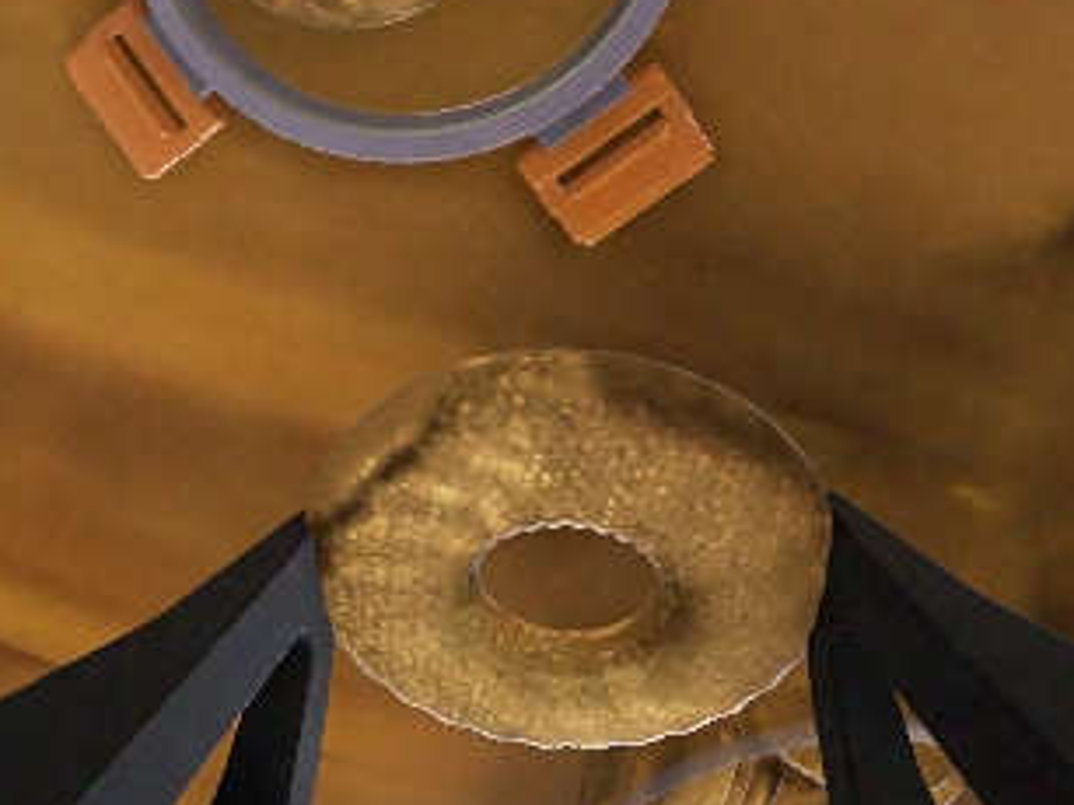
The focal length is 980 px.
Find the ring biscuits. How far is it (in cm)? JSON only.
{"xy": [746, 565], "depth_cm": 10.0}
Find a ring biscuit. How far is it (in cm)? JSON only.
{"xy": [771, 778], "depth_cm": 19.3}
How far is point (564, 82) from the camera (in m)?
0.188
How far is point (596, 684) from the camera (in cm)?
11.2
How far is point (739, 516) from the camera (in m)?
0.098
